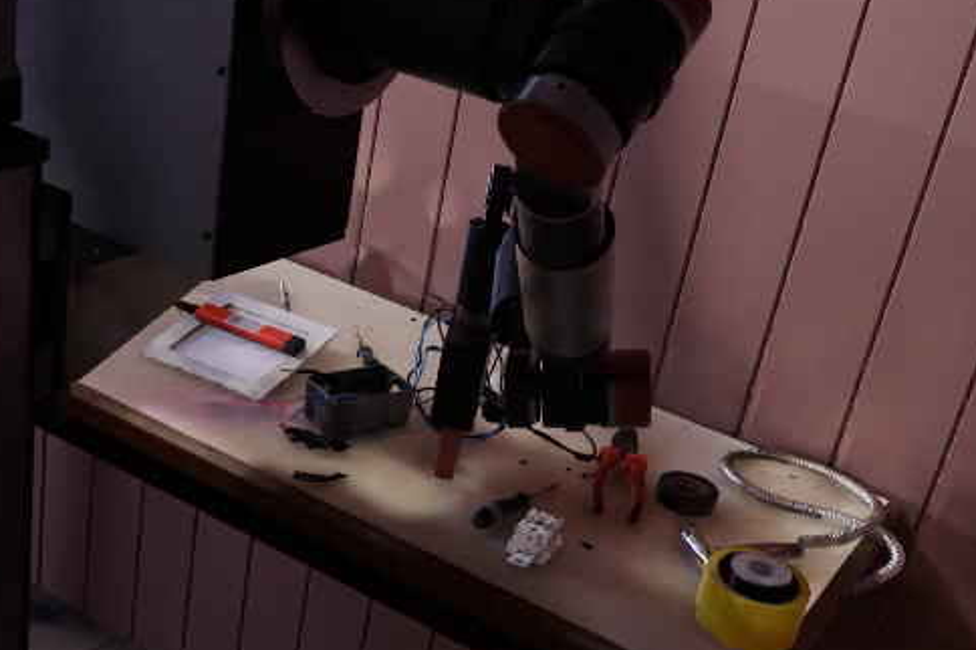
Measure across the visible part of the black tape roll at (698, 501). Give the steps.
Physical span ~ 6.5 cm
Opposite edges: (656, 486), (717, 501)
Apparent span = sqrt((717 - 656)**2 + (501 - 486)**2) = 63 px
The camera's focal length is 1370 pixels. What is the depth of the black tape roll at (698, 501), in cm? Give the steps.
Distance = focal length * physical span / apparent span = 1370 * 6.5 / 63 = 141.3 cm
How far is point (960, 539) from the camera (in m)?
1.514
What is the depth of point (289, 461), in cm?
141.3
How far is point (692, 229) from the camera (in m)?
1.573
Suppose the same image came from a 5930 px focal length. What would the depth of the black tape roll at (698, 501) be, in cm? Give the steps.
Distance = focal length * physical span / apparent span = 5930 * 6.5 / 63 = 611.8 cm
